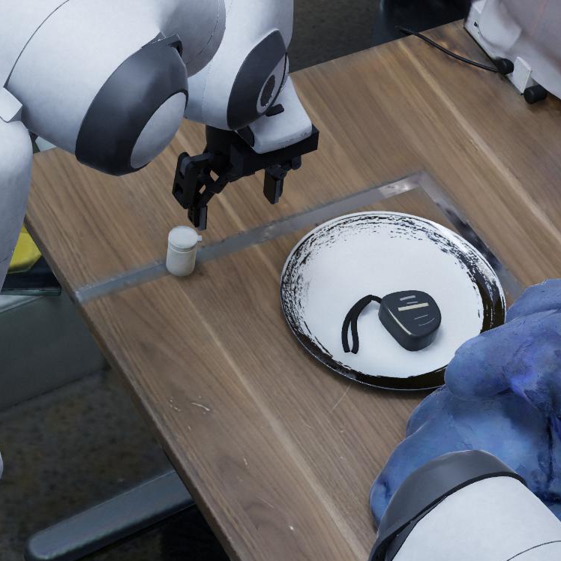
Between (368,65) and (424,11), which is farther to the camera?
(424,11)

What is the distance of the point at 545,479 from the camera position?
5.975 feet

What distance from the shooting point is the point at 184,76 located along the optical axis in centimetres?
131.6

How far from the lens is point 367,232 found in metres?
2.087

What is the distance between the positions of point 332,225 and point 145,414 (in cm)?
33.8

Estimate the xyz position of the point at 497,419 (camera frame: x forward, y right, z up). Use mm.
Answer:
(1852, 227, -145)

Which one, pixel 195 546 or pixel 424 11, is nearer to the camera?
pixel 424 11

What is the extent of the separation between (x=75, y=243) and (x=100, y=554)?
34.02 inches

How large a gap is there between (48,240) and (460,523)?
100.1 centimetres

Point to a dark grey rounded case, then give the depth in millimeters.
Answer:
(402, 315), 1980 millimeters

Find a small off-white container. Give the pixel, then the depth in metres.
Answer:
(178,261), 2.000 metres

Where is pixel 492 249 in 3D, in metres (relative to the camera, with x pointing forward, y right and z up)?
(2.104, 0.252, 0.037)

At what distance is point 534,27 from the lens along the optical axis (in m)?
2.209

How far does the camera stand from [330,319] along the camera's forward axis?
2004mm

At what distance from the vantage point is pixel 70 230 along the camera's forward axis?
204.6 centimetres

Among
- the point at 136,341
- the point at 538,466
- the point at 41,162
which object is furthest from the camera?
the point at 41,162

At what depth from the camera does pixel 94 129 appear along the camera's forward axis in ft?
4.196

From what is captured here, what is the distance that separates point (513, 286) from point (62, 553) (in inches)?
38.85

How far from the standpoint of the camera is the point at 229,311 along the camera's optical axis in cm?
199.8
